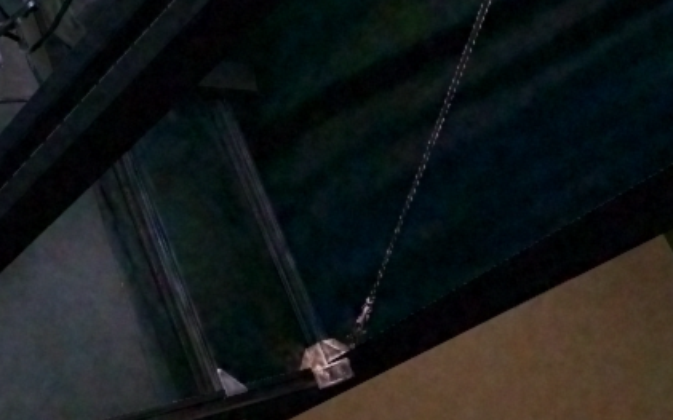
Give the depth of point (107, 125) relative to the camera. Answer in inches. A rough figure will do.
8 in

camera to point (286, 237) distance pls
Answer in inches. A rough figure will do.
40 in

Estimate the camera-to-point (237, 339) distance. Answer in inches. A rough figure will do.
36 in

